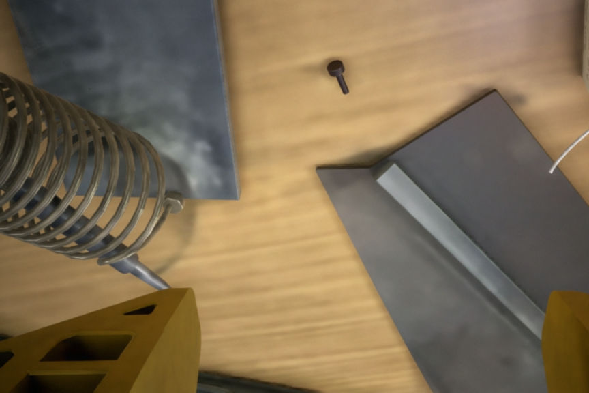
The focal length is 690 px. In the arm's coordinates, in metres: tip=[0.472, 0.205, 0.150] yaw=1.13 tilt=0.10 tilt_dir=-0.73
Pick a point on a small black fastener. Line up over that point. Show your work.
Small black fastener: at (333, 68)
Spot straight below the gripper: (372, 19)
Offset right in the picture ≈ -0.013 m
Offset up in the picture ≈ -0.016 m
Picture right, in the arm's axes = (cos(yaw), sin(yaw)) = (cos(1.13), sin(1.13)) = (0.427, 0.904)
Picture up, in the arm's axes = (-sin(yaw), cos(yaw)) = (-0.904, 0.427)
Move = offset right × picture right + offset up × picture up = -0.013 × (0.427, 0.904) + (-0.016) × (-0.904, 0.427) = (0.009, -0.019) m
Target = tip + move = (0.472, 0.205) + (0.009, -0.019) = (0.481, 0.186) m
Length of the move = √(0.009² + (-0.019)²) = 0.021 m
Lined up before the move (within 0.02 m)? 0.021 ≥ 0.02, so no
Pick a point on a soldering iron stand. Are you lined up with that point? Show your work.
Soldering iron stand: at (123, 81)
Spot straight below the gripper: (372, 19)
Offset right in the picture ≈ -0.087 m
Offset up in the picture ≈ -0.021 m
Picture right, in the arm's axes = (cos(yaw), sin(yaw)) = (cos(1.13), sin(1.13)) = (0.427, 0.904)
Picture up, in the arm's axes = (-sin(yaw), cos(yaw)) = (-0.904, 0.427)
Move = offset right × picture right + offset up × picture up = -0.087 × (0.427, 0.904) + (-0.021) × (-0.904, 0.427) = (-0.018, -0.088) m
Target = tip + move = (0.472, 0.205) + (-0.018, -0.088) = (0.454, 0.117) m
Length of the move = √((-0.018)² + (-0.088)²) = 0.090 m
Lined up (within 0.02 m)? 0.090 ≥ 0.02, so no
